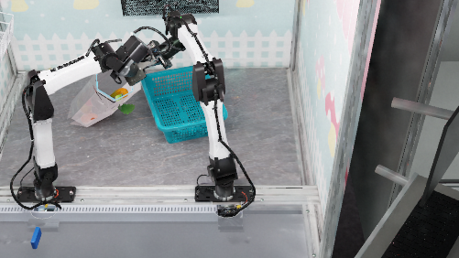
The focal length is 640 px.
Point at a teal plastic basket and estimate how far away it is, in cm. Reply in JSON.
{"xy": [147, 85], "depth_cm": 251.4}
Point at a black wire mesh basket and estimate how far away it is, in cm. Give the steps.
Position in the image: (200, 7)
Edge pixels: (121, 5), (218, 3)
Apparent size = sqrt((218 - 121)**2 + (5 - 3)**2) = 97 px
Physical size ~ 35.7 cm
Distance from the camera = focal length * physical size / apparent size = 640 * 35.7 / 97 = 235.5 cm
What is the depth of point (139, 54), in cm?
197.5
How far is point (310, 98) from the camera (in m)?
2.314
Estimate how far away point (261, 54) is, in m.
2.707
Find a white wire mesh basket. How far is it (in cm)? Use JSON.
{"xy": [5, 41], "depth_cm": 224.8}
